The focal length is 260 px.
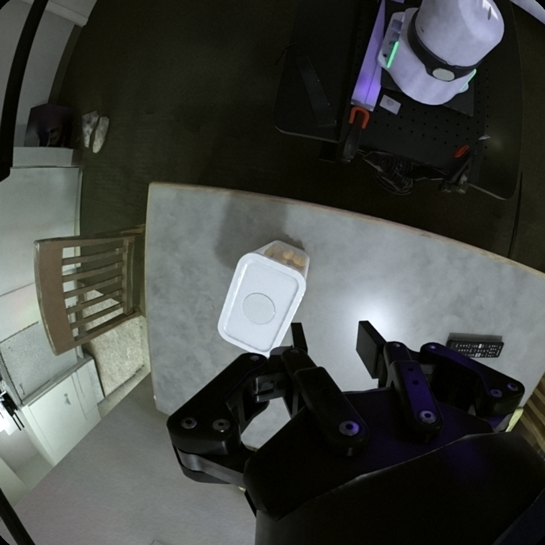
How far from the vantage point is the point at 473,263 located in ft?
1.433

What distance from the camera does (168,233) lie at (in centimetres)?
57.4

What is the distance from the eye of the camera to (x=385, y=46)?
1.066ft

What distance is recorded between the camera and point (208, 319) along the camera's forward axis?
611 mm

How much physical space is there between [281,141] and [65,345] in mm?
1279

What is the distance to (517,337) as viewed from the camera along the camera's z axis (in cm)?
44.2

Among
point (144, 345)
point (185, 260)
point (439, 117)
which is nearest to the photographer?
point (439, 117)

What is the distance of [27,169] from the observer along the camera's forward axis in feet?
3.340

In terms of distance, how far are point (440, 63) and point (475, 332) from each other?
0.552 metres

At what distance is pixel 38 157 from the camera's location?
1.076m

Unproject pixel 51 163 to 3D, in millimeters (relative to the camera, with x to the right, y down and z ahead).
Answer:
(-1480, -729, 1197)

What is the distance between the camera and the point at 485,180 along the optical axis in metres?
0.411

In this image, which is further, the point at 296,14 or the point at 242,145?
the point at 242,145

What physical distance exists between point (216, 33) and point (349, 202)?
1.258 meters

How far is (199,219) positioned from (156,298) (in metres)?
0.248

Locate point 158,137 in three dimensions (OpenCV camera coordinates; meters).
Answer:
(-0.666, -0.785, 1.281)

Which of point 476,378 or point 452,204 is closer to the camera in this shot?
point 476,378
